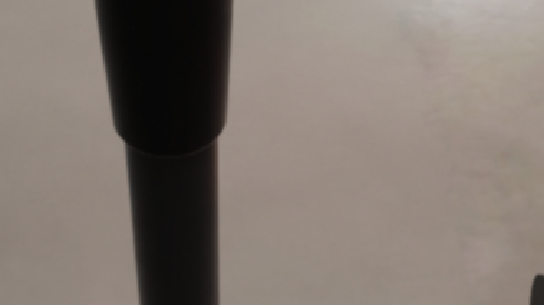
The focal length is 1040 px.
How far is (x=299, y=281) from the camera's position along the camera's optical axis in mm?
825

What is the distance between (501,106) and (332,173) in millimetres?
190

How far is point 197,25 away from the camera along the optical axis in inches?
9.57

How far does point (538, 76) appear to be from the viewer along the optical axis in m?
1.024

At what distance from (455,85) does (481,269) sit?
23.4cm

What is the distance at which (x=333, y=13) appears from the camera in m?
1.093

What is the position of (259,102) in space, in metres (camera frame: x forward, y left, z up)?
(0.984, 0.012, 0.048)

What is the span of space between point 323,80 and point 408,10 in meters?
0.153

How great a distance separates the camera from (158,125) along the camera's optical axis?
26.3 cm

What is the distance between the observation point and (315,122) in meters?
0.965

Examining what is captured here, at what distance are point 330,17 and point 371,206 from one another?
0.275 m

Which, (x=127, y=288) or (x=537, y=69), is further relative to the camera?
(x=537, y=69)

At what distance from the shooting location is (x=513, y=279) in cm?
83.3

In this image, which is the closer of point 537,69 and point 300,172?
point 300,172

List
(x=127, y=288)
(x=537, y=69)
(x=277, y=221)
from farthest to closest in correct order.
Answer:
(x=537, y=69) → (x=277, y=221) → (x=127, y=288)

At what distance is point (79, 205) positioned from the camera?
2.882 ft

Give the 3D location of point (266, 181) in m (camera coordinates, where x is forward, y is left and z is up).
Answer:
(0.907, 0.005, -0.025)

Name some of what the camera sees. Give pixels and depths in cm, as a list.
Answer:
- black phone stand (168,125): 26.3 cm
